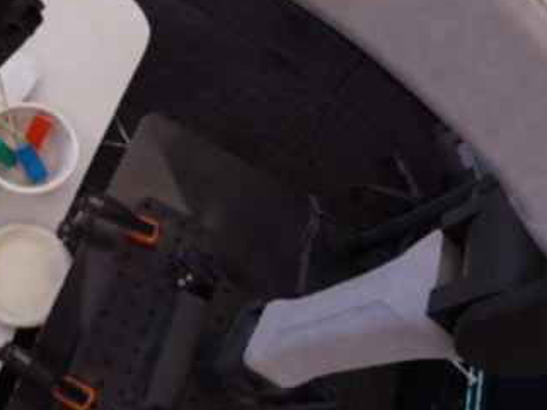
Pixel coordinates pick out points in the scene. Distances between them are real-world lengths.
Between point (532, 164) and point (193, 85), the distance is 74.1 inches.
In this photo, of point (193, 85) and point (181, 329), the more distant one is point (193, 85).
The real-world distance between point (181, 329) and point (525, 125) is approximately 17.3 inches.
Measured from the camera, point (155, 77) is 70.5 inches away.
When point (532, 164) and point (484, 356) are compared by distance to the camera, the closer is point (532, 164).
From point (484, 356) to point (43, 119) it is 24.7 inches.
